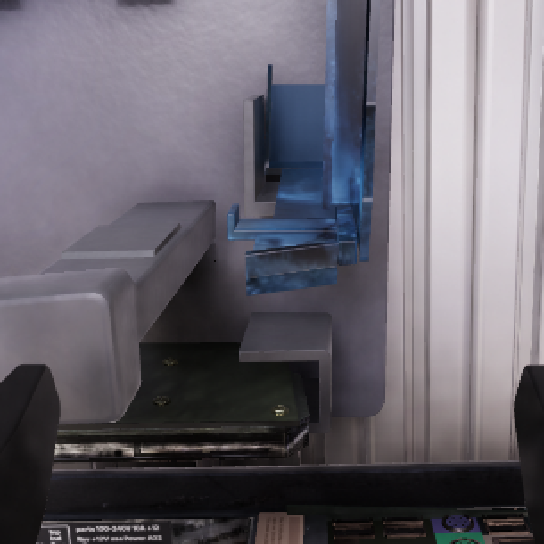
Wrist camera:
> Quick sanity check: the empty blue drive caddy at 330,159 more than 0.35 meters out from the camera? Reply YES or NO.
NO
> Say how far the empty blue drive caddy at 330,159 is from the spot at 321,115. Answer in m.
around 0.128 meters
> Does the spot at 25,204 appear deeper in the image than the spot at 0,327? Reply YES or NO.
YES
> Say the depth of the spot at 480,537. Answer in m.
around 0.272 meters
> Estimate the camera's range to the spot at 6,36. Answer in m.
around 0.271 meters
> Let me know the depth of the spot at 407,18. Answer in m.
around 0.280 meters
> Distance between the spot at 407,18 and the spot at 0,327 please
Answer in m.
around 0.187 meters
